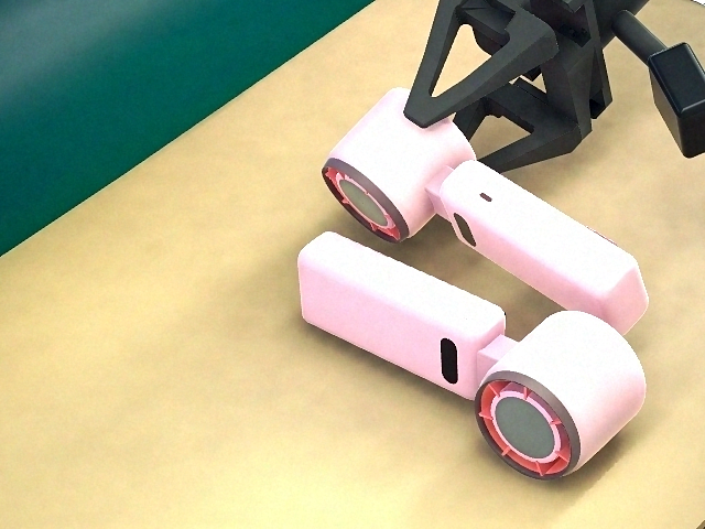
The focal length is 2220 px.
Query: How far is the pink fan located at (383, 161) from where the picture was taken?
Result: About 109.3 cm
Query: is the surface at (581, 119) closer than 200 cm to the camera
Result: Yes
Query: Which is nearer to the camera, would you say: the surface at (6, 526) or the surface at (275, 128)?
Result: The surface at (6, 526)
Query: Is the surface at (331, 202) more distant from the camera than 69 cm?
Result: Yes
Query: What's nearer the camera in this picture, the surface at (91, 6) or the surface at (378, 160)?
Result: The surface at (378, 160)
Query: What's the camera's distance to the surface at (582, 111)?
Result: About 115.5 cm
